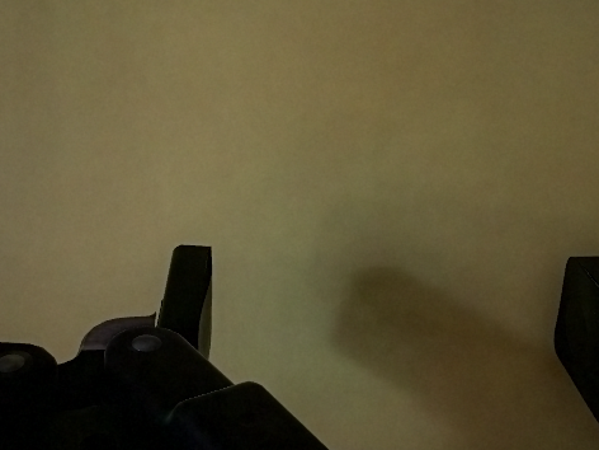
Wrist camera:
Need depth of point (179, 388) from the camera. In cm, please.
Roughly 11cm.
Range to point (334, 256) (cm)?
Roughly 19cm.
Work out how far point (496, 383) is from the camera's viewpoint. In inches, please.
Roughly 7in.
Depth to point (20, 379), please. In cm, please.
Roughly 11cm.
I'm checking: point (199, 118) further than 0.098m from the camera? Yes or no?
Yes.
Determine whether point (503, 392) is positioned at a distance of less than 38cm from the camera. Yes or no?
Yes.
